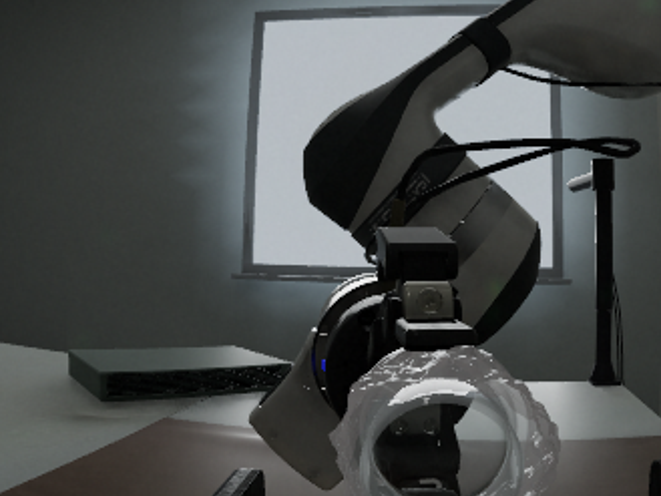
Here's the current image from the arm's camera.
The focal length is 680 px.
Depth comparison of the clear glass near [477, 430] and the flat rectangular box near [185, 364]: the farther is the flat rectangular box.
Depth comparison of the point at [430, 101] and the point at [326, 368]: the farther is the point at [430, 101].
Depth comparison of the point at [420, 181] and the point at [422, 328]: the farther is the point at [420, 181].
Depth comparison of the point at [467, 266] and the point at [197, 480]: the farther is the point at [197, 480].
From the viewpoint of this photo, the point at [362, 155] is 42.9 cm away.
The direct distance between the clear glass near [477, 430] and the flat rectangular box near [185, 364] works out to 116.3 cm.
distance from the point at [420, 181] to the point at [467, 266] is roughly 6.2 cm
